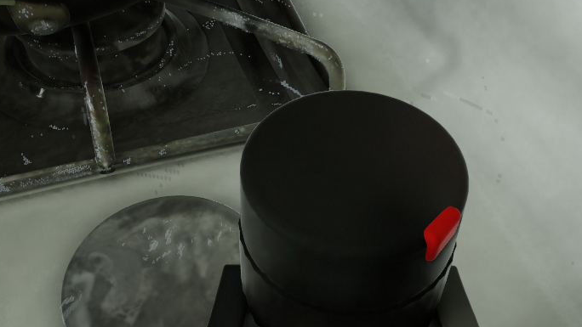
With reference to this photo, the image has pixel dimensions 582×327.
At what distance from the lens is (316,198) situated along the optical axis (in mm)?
107

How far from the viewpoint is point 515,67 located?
0.284 meters

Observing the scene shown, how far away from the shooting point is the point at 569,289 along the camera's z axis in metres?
0.244

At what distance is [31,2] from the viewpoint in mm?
233

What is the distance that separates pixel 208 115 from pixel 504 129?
0.139 metres

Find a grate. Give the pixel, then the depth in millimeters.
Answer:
[275, 31], 285 millimeters

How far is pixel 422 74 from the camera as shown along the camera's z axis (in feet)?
1.050

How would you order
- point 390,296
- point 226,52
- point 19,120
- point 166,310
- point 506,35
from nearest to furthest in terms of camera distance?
point 390,296, point 166,310, point 506,35, point 19,120, point 226,52

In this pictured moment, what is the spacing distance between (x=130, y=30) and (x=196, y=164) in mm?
78

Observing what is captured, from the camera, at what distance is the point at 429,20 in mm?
331

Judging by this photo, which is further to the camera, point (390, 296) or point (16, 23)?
point (16, 23)

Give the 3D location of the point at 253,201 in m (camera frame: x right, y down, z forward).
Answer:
(-0.006, 0.006, 0.107)

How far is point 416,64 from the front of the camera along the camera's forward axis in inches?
12.77

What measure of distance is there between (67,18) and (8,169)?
0.273 ft

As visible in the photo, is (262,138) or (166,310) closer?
(262,138)

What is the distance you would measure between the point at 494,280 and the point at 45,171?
0.180 meters

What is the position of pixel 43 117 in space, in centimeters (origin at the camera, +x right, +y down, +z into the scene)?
(-11.6, -2.2, 31.5)

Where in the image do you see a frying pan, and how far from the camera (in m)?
(2, 3), 0.227 m

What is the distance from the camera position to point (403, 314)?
4.49 inches
